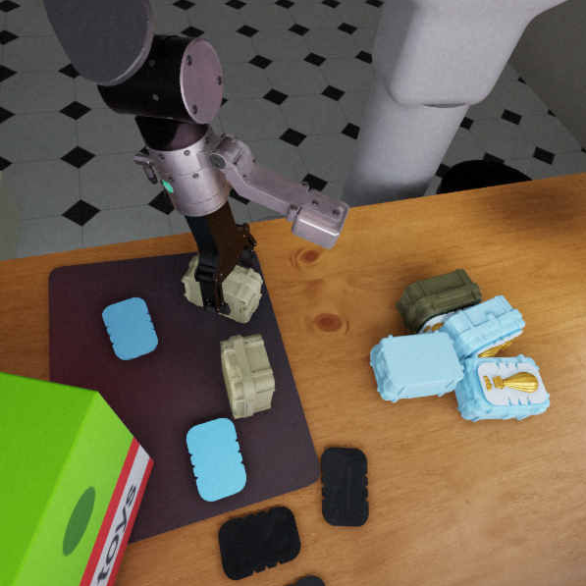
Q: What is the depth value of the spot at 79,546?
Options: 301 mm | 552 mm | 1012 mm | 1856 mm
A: 301 mm
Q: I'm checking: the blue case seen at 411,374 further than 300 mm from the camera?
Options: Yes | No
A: Yes
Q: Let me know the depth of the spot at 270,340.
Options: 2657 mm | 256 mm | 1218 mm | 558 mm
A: 558 mm
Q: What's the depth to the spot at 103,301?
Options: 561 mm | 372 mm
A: 561 mm
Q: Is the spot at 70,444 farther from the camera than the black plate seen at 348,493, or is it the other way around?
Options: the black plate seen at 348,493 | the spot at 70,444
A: the black plate seen at 348,493
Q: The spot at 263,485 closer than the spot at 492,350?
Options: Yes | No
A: Yes
